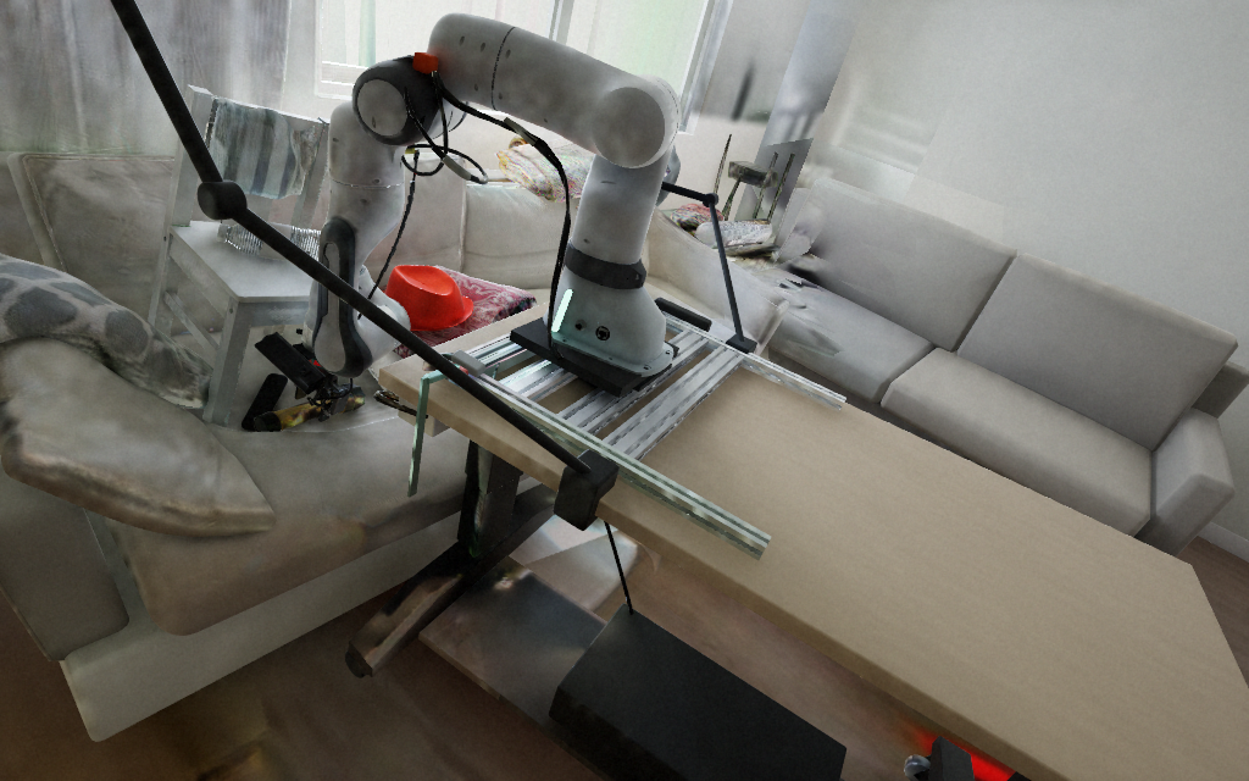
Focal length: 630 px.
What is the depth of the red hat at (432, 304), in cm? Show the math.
Real span ≈ 18.8 cm
Edges: (404, 264), (449, 328)
Apparent span = √((449 − 404)² + (328 − 264)²) = 78 px
Depth = focal length × real span ÷ apparent span = 630 × 18.8 ÷ 78 = 151.8 cm
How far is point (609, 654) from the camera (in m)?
1.162
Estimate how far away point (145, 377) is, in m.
1.060
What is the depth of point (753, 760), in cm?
106.0
